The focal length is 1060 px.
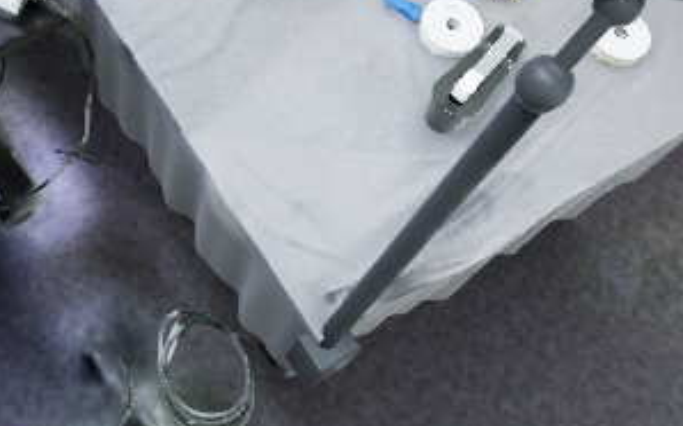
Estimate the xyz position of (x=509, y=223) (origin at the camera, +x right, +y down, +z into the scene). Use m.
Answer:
(0.203, 0.012, 1.328)

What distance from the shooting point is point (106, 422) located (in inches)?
71.59

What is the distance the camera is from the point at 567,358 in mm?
2081

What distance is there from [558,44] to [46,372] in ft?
3.356

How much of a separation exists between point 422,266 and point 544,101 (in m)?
0.550

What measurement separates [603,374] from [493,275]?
27.2 centimetres

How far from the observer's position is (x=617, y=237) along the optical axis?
2211 mm

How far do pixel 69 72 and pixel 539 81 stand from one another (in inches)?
58.79

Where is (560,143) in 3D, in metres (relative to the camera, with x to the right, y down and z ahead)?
(0.276, -0.090, 1.390)

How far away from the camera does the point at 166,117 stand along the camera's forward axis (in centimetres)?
130.7

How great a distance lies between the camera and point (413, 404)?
197.0 centimetres

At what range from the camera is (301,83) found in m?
1.334

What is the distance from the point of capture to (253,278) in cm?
132.3

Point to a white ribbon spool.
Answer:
(459, 44)

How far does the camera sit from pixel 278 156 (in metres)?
1.286
